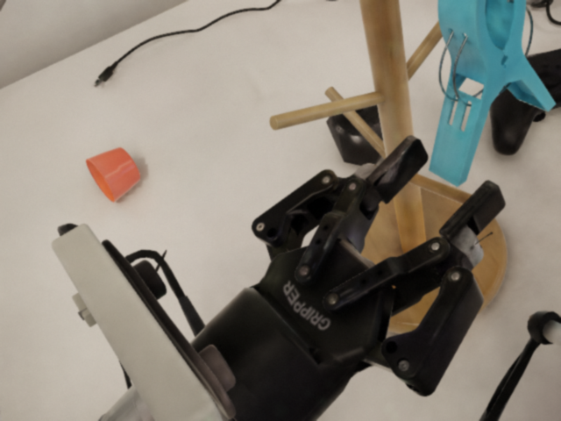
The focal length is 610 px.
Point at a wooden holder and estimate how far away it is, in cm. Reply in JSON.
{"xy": [387, 45], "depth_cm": 36.6}
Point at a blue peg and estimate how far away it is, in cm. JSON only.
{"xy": [496, 24], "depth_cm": 30.1}
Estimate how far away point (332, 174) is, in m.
0.350
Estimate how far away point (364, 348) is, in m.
0.290
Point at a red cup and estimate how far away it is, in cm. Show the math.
Location: (116, 178)
Opposite edges: (102, 152), (127, 191)
Size in pixels = sqrt((127 - 102)^2 + (191 - 152)^2) = 46 px
True size: about 5.2 cm
Depth = focal length * true size / size in pixels = 610 * 5.2 / 46 = 69.0 cm
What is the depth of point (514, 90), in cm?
35.1
